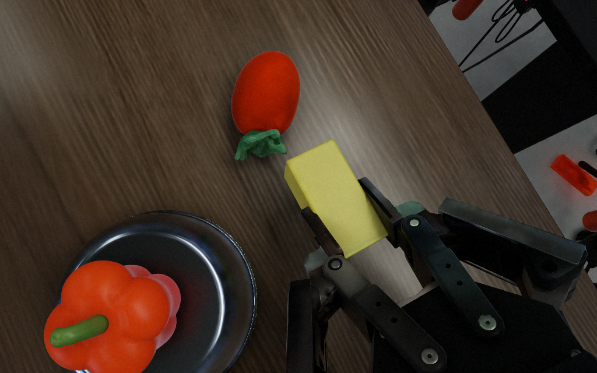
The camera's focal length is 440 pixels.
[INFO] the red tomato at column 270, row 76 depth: 26.4 cm
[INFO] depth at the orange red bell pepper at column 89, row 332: 16.1 cm
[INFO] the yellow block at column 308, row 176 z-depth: 23.1 cm
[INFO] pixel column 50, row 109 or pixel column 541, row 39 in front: Pixel column 50, row 109
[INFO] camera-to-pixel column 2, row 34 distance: 30.0 cm
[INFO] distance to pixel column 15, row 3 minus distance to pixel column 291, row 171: 7.4 cm
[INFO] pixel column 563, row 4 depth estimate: 32.1 cm
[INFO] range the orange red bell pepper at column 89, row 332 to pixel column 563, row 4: 36.5 cm
